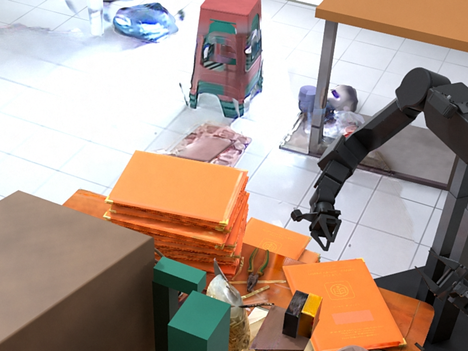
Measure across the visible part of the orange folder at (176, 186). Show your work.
Real size ~ 34.1 cm
Endpoints: (120, 175), (237, 198)
Size in pixels = sqrt((237 - 120)**2 + (198 - 175)**2) = 119 px
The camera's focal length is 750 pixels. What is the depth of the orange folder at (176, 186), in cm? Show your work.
Depth = focal length * real size / size in pixels = 750 * 34.1 / 119 = 214.9 cm
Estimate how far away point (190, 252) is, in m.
2.084
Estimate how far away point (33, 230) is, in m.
1.451
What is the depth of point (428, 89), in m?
2.190
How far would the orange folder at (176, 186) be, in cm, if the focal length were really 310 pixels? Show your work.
Depth = focal length * real size / size in pixels = 310 * 34.1 / 119 = 88.8 cm
